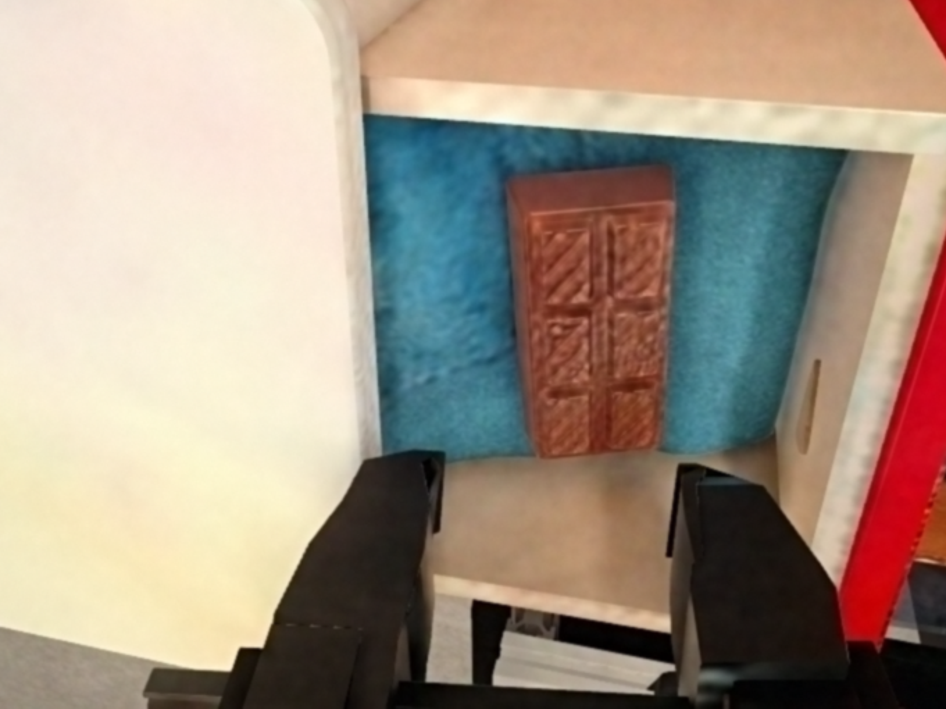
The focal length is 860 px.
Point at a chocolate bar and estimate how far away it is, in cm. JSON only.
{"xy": [584, 399], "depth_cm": 17.6}
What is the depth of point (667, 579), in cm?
17.4
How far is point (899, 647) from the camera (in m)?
0.329
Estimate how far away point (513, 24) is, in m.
0.138
